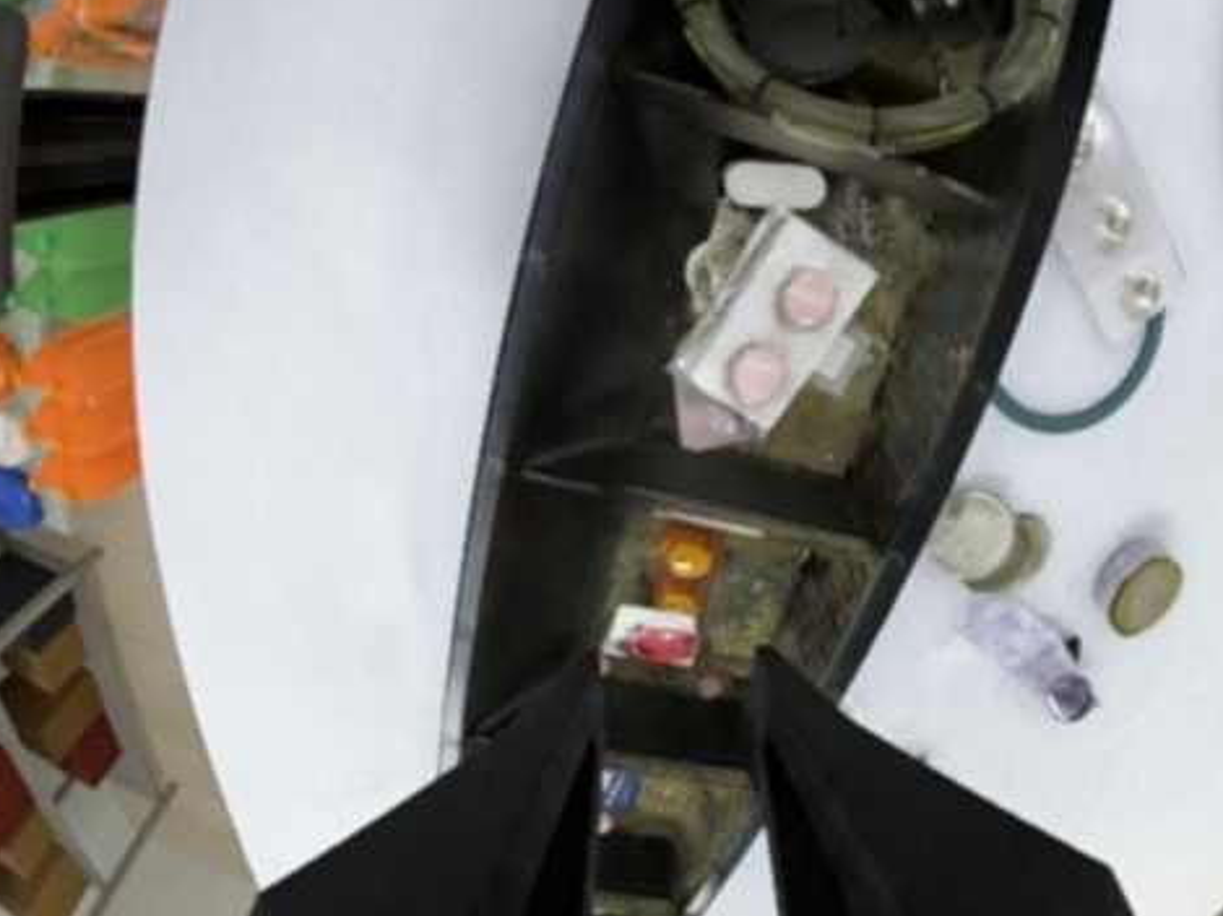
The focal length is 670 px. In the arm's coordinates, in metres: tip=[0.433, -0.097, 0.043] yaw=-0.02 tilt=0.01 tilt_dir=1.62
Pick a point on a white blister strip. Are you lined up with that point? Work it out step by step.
White blister strip: pixel (755, 373)
Spot straight below the gripper: (673, 559)
Gap right in the image ≈ 0.017 m
Gap up in the image ≈ 0.044 m
Image right, in the arm's axes = (cos(yaw), sin(yaw)) = (cos(-0.02), sin(-0.02)) = (1.000, -0.020)
Image up, in the arm's axes = (-sin(yaw), cos(yaw)) = (0.020, 1.000)
Move = gap right * image right + gap up * image up = 0.017 * (1.000, -0.020) + 0.044 * (0.020, 1.000) = (0.018, 0.044) m
Target = tip + move = (0.433, -0.097) + (0.018, 0.044) = (0.451, -0.053) m
Distance to move = sqrt(0.018^2 + 0.044^2) = 0.048 m
Lined up (within 0.02 m)? 0.048 >= 0.02, so no
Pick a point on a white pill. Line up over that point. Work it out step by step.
White pill: pixel (745, 188)
Spot straight below the gripper: (673, 559)
Gap right in the image ≈ 0.015 m
Gap up in the image ≈ 0.080 m
Image right, in the arm's axes = (cos(yaw), sin(yaw)) = (cos(-0.02), sin(-0.02)) = (1.000, -0.020)
Image up, in the arm's axes = (-sin(yaw), cos(yaw)) = (0.020, 1.000)
Move = gap right * image right + gap up * image up = 0.015 * (1.000, -0.020) + 0.080 * (0.020, 1.000) = (0.017, 0.080) m
Target = tip + move = (0.433, -0.097) + (0.017, 0.080) = (0.450, -0.017) m
Distance to move = sqrt(0.017^2 + 0.080^2) = 0.082 m
Already lined up (within 0.02 m)? 0.082 >= 0.02, so no
